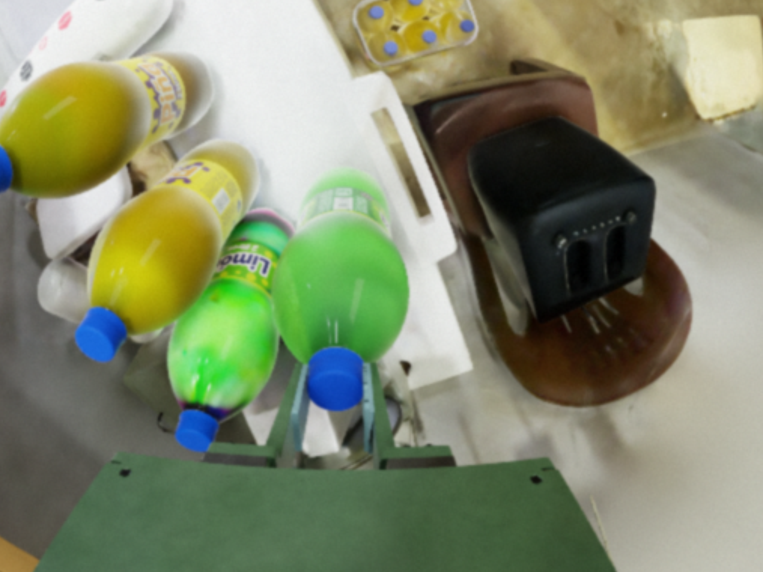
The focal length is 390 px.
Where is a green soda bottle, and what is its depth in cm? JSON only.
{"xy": [331, 279], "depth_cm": 22.1}
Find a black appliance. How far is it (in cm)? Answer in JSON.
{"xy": [548, 175], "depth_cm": 54.5}
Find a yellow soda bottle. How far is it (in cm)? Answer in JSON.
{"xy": [154, 91], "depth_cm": 25.2}
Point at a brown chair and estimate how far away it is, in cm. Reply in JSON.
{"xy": [595, 371], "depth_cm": 60.0}
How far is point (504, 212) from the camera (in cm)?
55.5
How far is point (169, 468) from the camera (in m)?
0.112
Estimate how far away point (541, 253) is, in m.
0.542
